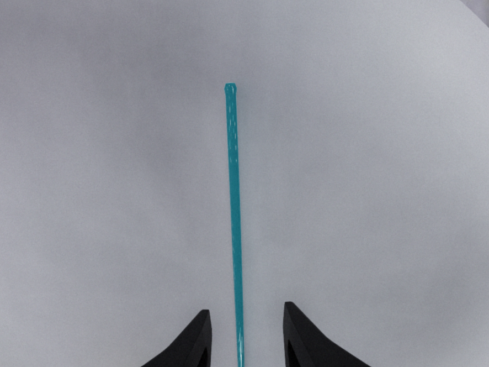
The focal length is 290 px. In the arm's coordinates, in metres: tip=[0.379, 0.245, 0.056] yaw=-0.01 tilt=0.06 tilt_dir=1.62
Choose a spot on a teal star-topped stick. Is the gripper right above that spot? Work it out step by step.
Teal star-topped stick: pixel (232, 88)
Going straight down, the gripper lands at: (247, 286)
Gap right in the image ≈ -0.002 m
Gap up in the image ≈ 0.085 m
Image right, in the arm's axes = (cos(yaw), sin(yaw)) = (cos(-0.01), sin(-0.01)) = (1.000, -0.010)
Image up, in the arm's axes = (-sin(yaw), cos(yaw)) = (0.010, 1.000)
Move = gap right · image right + gap up · image up = -0.002 · (1.000, -0.010) + 0.085 · (0.010, 1.000) = (-0.001, 0.085) m
Target = tip + move = (0.379, 0.245) + (-0.001, 0.085) = (0.378, 0.330) m
Length of the move = √((-0.001)² + 0.085²) = 0.085 m
Lined up (within 0.02 m)? 0.085 ≥ 0.02, so no
